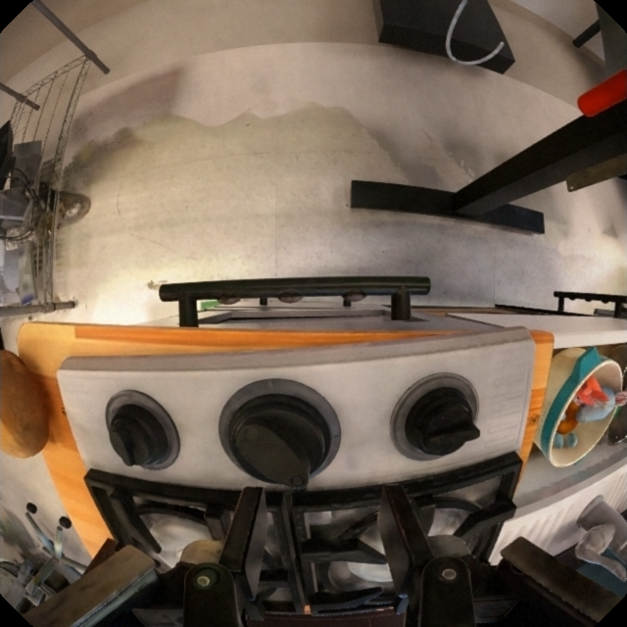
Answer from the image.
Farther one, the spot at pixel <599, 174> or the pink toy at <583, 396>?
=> The pink toy at <583, 396>, I'd say.
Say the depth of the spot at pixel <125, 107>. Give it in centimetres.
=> Estimated at 64.8 cm.
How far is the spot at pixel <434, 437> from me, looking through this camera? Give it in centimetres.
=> 11.3 cm or so.
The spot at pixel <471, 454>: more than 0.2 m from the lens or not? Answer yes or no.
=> no
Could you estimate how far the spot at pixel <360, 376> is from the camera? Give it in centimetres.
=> Around 13.0 cm.
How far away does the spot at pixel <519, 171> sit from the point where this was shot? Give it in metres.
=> Its depth is about 0.369 m.
